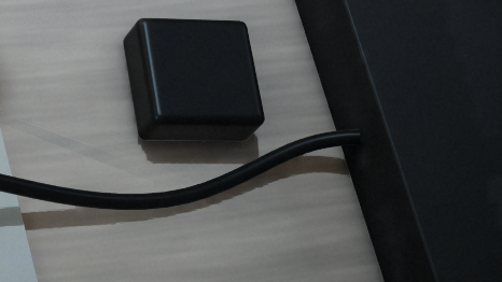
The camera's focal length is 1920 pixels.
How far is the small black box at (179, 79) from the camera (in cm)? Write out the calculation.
Real span ≈ 12.7 cm
Edges: (129, 79), (257, 79)
Apparent span = 257 − 129 = 128 px
Depth = focal length × real span ÷ apparent span = 1920 × 12.7 ÷ 128 = 190.5 cm
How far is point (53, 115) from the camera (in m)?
1.86
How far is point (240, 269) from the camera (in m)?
1.85
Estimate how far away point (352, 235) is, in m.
1.91
